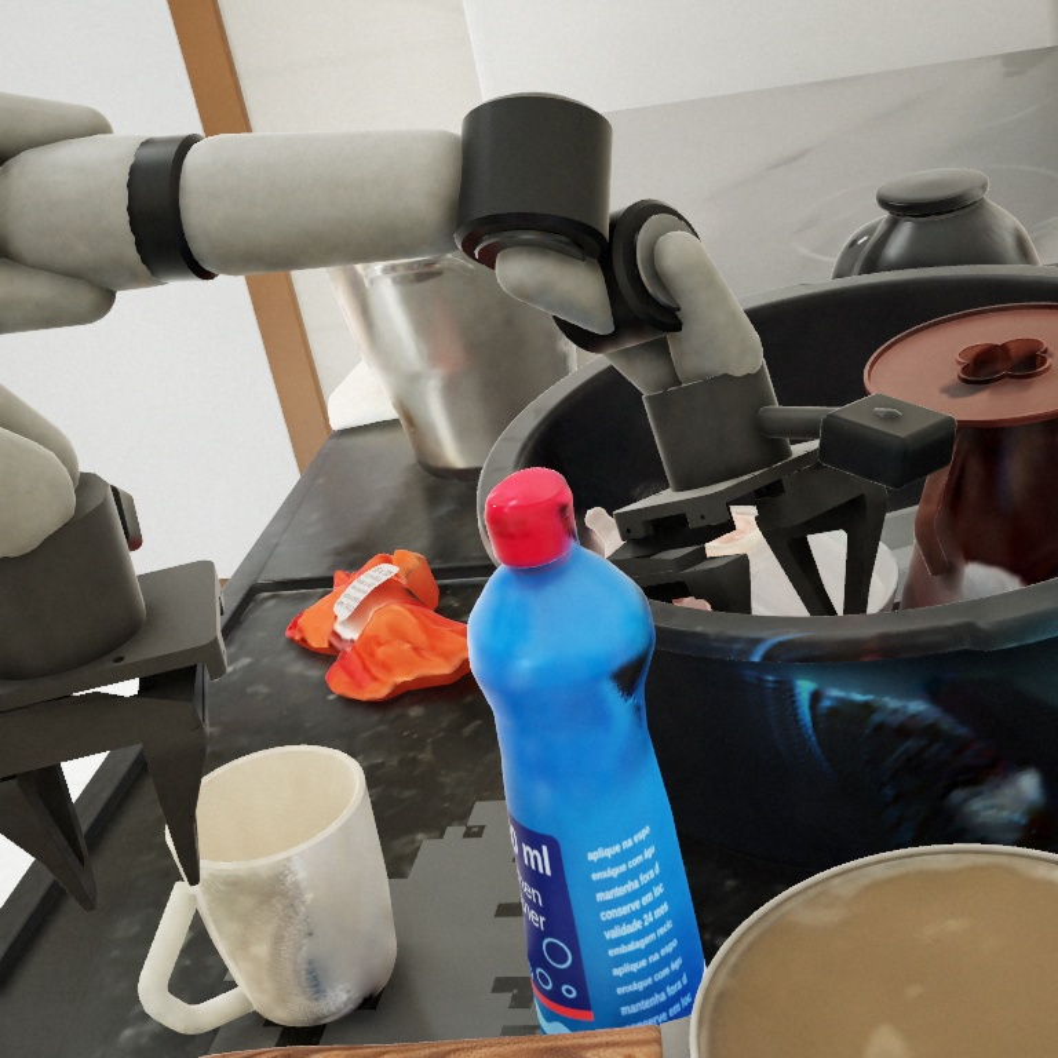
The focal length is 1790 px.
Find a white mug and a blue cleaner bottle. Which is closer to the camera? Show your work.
White mug: pixel (292, 920), depth ≈ 73.2 cm
Blue cleaner bottle: pixel (588, 699), depth ≈ 61.0 cm
Depths: 61.0 < 73.2
Closer to the camera: blue cleaner bottle
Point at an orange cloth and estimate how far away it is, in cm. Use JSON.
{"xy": [354, 619], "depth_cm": 105.3}
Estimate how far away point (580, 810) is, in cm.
62.7
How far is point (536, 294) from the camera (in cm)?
73.5
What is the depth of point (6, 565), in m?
0.535
